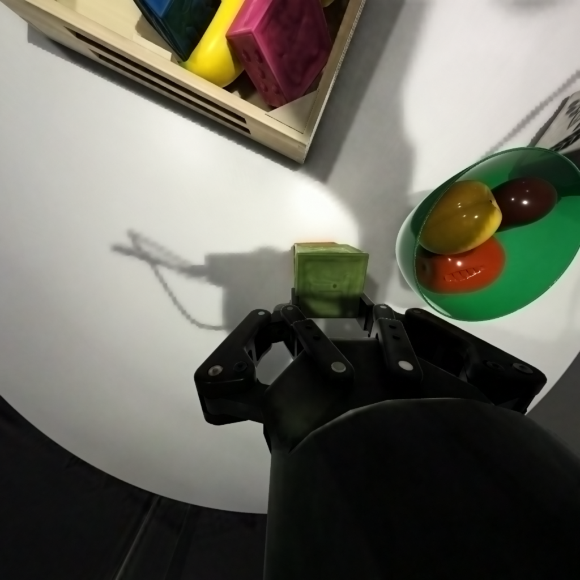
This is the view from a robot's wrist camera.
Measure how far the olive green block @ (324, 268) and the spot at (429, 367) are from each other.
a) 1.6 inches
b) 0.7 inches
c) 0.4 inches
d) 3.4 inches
d
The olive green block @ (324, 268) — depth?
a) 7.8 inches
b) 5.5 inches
b
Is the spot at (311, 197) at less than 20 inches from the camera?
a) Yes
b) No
a
